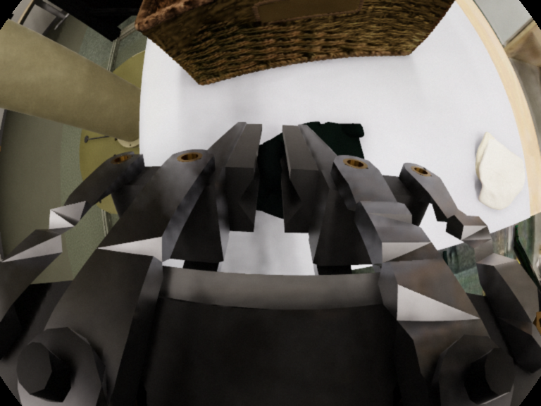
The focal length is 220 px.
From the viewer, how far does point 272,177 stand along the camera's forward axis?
3.71 inches

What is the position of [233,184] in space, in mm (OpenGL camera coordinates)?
(-10, 5, -59)

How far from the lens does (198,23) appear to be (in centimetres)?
12.9

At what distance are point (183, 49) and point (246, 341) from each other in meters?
0.220

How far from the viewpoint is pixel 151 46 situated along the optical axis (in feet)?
0.809

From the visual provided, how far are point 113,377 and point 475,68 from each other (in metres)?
0.370

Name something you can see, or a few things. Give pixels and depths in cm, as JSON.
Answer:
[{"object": "cream sock", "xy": [496, 183], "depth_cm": 15.1}]

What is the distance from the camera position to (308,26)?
150 millimetres

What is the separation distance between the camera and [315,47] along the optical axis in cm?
18.0

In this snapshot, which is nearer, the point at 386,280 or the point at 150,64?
the point at 386,280

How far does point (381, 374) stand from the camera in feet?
0.050

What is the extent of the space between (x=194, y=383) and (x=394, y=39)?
270mm

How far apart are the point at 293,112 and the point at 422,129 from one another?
5.40 inches

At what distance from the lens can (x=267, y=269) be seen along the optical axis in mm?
216

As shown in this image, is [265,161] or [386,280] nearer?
[386,280]

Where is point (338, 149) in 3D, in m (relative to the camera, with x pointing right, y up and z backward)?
(0.058, 0.046, -0.178)

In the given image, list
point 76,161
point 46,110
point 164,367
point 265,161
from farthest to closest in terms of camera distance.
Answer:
point 76,161, point 46,110, point 265,161, point 164,367

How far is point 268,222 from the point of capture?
21.5 centimetres
